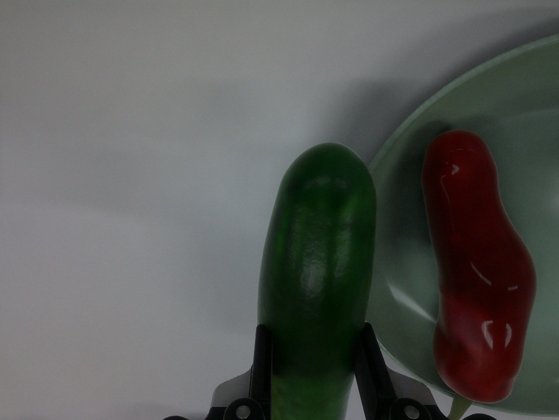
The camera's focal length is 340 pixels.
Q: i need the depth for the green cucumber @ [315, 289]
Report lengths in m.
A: About 0.120 meters.
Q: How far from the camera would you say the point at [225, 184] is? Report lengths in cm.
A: Estimated at 20.6 centimeters.
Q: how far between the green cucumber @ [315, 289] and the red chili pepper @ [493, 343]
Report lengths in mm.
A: Just about 98 millimeters.
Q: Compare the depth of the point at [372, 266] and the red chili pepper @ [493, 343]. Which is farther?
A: It would be the red chili pepper @ [493, 343].
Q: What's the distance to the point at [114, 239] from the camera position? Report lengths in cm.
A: 23.7 centimeters, roughly.
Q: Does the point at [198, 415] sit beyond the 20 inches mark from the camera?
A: no
